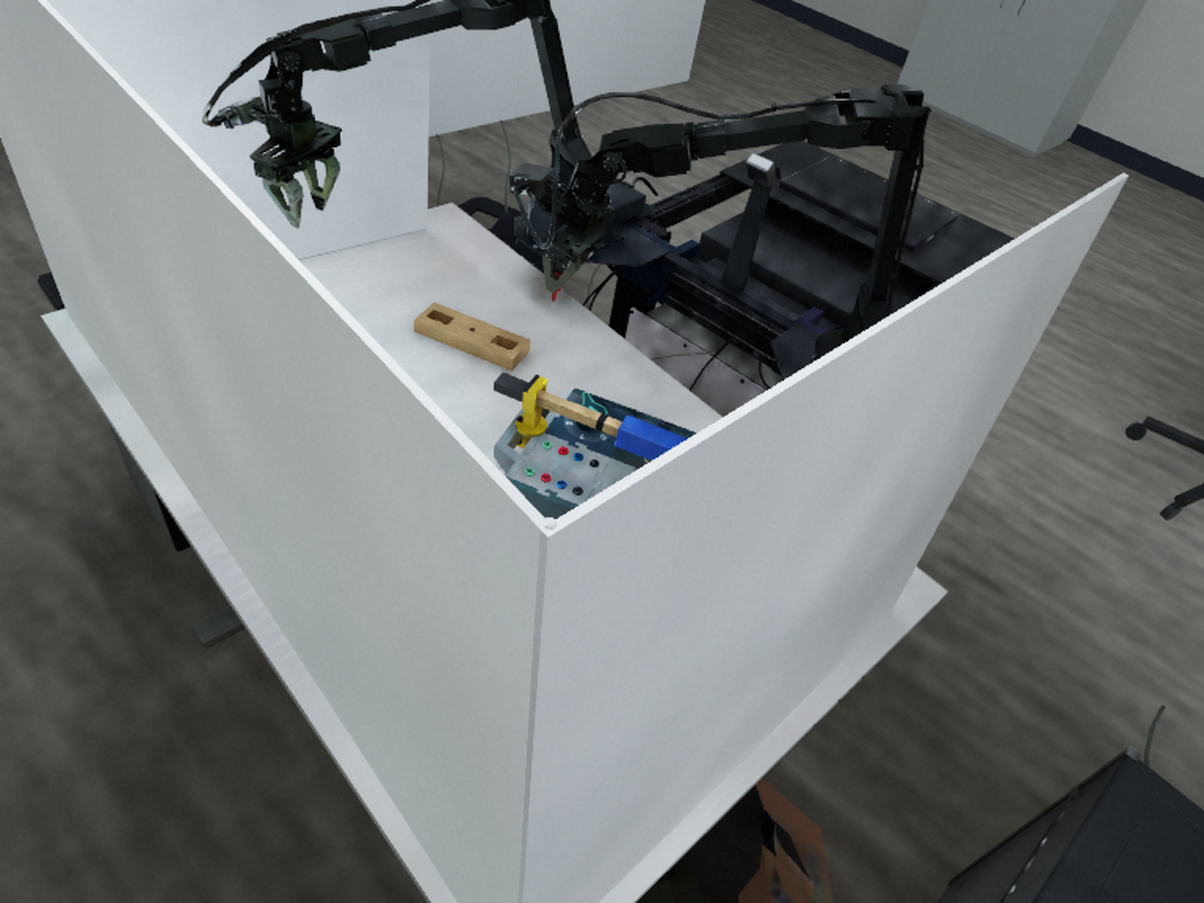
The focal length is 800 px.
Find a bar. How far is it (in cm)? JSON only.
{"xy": [604, 425], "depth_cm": 105.2}
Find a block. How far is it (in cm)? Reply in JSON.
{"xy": [442, 319], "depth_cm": 138.7}
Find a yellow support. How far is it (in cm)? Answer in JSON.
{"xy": [527, 425], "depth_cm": 110.9}
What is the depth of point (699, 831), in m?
0.85
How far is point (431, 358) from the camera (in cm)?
133.2
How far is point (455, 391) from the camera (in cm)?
128.3
